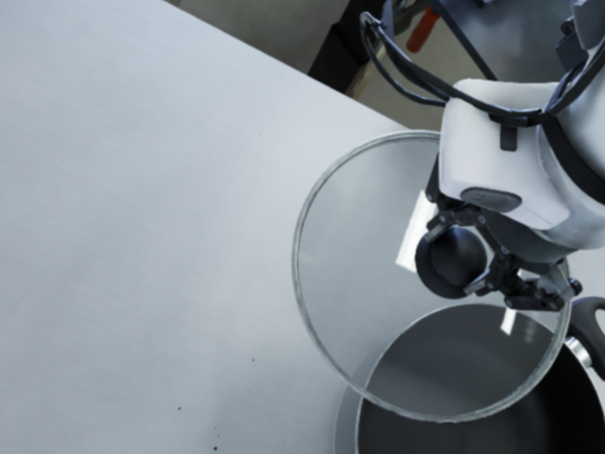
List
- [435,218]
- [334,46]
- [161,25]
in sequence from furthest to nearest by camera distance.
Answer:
[334,46], [161,25], [435,218]

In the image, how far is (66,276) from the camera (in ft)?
2.361

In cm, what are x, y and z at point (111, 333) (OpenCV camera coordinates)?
(-17.1, 9.6, 71.3)

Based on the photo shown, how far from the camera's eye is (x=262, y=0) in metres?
1.934

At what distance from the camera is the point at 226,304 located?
2.442ft

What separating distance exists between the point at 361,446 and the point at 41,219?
0.365 metres

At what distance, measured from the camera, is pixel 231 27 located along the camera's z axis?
189.1cm

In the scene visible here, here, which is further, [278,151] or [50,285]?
[278,151]

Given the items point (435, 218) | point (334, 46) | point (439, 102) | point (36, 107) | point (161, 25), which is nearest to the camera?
point (439, 102)

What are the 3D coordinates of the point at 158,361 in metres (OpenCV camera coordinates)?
(-0.130, 0.123, 0.715)

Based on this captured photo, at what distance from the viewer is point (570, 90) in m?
0.347

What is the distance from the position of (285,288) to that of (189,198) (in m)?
0.129

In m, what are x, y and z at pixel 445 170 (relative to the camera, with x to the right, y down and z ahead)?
(0.075, -0.030, 0.395)

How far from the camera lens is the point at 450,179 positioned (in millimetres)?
391

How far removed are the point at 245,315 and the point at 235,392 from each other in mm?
73

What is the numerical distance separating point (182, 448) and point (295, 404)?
0.109 meters

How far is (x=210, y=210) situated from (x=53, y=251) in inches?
5.78

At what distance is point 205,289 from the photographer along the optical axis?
0.744 meters

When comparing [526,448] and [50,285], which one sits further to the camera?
[526,448]

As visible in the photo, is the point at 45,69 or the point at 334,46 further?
the point at 334,46

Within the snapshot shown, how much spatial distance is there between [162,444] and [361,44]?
70.0 cm

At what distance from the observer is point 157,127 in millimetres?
782

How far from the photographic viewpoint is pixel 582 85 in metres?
0.341
